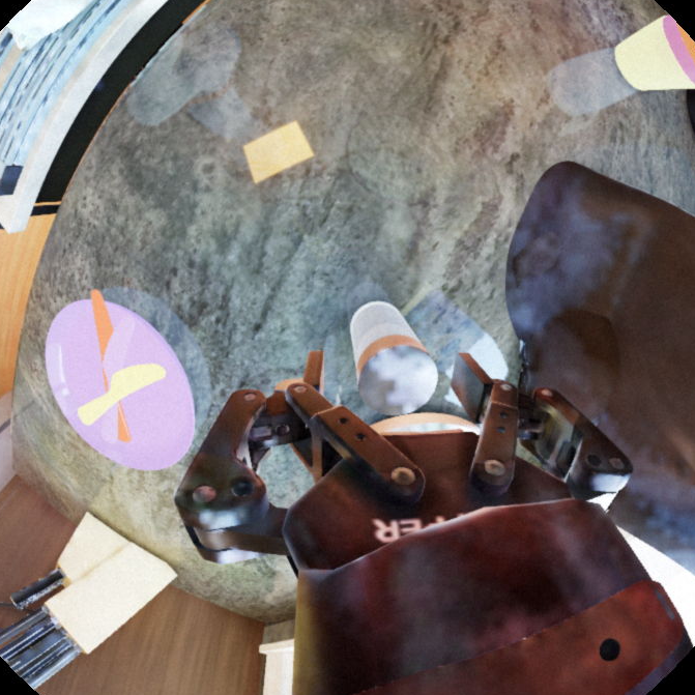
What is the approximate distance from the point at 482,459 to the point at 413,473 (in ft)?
0.067

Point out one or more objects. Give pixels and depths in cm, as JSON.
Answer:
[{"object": "wooden knife block", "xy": [97, 590], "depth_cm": 25.9}, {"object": "spice bottle", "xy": [372, 324], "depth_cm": 19.6}, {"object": "orange plastic knife", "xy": [95, 295], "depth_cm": 20.2}, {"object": "yellow plastic knife", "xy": [154, 372], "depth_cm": 21.3}]

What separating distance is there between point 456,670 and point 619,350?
301 millimetres

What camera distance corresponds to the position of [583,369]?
225 millimetres

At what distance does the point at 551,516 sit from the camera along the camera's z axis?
3.7cm

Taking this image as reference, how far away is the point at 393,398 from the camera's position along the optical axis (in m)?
0.169

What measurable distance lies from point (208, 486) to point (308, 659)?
49 mm

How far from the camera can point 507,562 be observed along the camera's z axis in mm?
32

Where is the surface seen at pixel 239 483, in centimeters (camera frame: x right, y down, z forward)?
(-2.8, 3.5, 7.4)

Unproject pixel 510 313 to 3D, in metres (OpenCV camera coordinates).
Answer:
(0.140, -0.029, 0.250)

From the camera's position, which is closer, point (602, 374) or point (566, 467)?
point (566, 467)

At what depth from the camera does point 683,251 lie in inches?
5.82

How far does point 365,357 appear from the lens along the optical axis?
166 mm

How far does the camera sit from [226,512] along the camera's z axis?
66 millimetres

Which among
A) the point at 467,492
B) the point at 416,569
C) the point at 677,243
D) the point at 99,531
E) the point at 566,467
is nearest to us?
the point at 416,569

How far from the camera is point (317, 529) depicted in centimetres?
6.4

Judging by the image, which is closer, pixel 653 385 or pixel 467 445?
pixel 467 445

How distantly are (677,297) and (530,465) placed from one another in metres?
0.237
